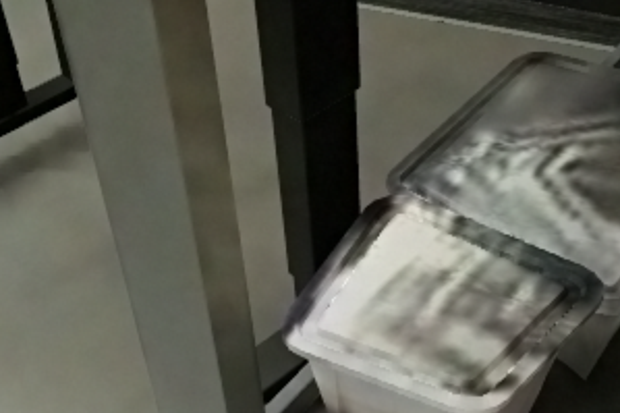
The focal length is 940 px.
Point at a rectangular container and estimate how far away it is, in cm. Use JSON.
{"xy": [436, 355], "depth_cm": 40.3}
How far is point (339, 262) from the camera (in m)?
0.458
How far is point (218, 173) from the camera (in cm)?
31.2
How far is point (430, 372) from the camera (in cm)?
39.8
